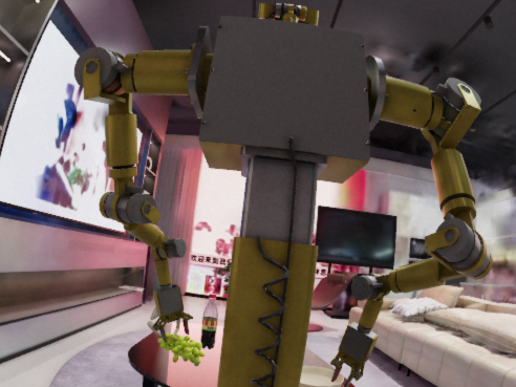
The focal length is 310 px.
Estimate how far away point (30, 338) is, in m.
1.632
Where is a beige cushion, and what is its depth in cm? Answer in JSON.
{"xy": [514, 329], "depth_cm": 118.9}
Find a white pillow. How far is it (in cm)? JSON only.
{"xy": [413, 310], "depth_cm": 240.1}
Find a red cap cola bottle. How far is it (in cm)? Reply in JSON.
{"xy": [212, 314], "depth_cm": 125.2}
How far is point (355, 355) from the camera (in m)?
0.814
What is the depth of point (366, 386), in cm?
179.2
